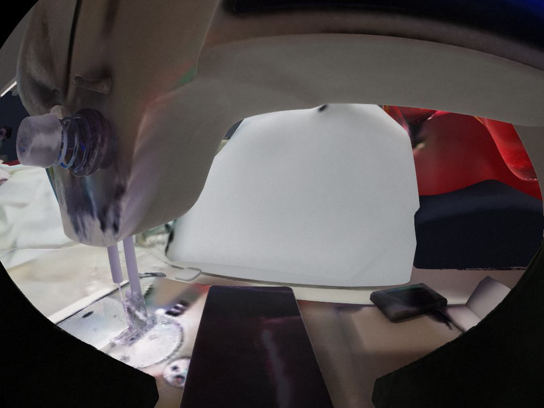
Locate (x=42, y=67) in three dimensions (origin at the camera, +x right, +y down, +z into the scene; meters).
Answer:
(-0.097, -0.058, 0.070)

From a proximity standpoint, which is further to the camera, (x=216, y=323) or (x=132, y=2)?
(x=216, y=323)

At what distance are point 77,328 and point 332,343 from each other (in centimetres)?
17.9

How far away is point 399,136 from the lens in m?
0.211

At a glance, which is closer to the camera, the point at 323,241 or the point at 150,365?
the point at 150,365

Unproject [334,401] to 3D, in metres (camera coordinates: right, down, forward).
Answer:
(0.031, 0.097, 0.101)

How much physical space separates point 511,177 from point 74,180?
406 millimetres

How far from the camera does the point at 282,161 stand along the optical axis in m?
0.234

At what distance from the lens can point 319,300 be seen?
8.10 inches

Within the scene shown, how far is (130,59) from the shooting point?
73 mm

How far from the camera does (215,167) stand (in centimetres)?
27.0

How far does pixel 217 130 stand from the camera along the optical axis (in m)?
0.127

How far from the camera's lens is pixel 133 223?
10.0cm

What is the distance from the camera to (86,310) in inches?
6.42

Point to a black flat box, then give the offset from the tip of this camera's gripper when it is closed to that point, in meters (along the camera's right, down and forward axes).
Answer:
[410, 297], offset (0.115, 0.009, 0.101)

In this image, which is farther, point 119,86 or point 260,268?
point 260,268

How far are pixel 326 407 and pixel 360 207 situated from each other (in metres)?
0.160

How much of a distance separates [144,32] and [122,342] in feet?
0.533
